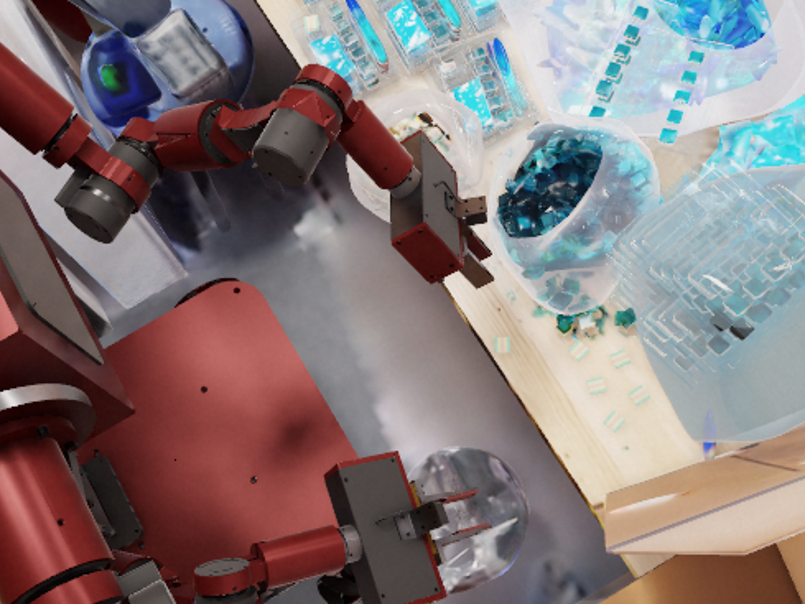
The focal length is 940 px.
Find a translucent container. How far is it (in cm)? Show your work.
Pixel: (675, 86)
Edge pixels: (569, 44), (719, 96)
Size in pixels = sqrt((719 - 569)^2 + (96 - 44)^2) = 159 px
Actual size: about 20.3 cm
Distance = focal length * actual size / size in pixels = 940 * 20.3 / 159 = 120.0 cm
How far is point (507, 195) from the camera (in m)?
1.25
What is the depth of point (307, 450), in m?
1.67
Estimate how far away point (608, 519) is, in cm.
107.1
